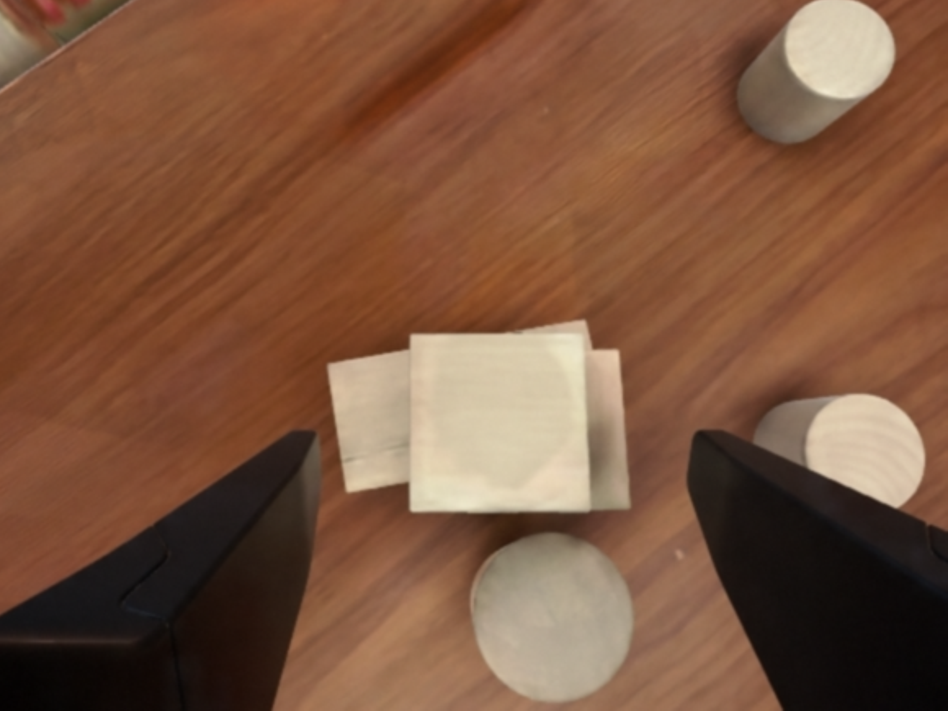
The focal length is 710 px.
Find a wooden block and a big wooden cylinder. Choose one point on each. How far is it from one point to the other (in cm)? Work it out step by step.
Wooden block: pixel (476, 451), depth ≈ 11.5 cm
Big wooden cylinder: pixel (553, 636), depth ≈ 13.6 cm
Gap across the image ≈ 4.2 cm
Depth gap = 13.6 - 11.5 = 2.1 cm
Distance = √(gap across the image² + depth gap²) = √(4.2² + 2.1²) = 4.7 cm
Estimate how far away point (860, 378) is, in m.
0.203
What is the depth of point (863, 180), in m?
0.212
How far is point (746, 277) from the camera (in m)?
0.208
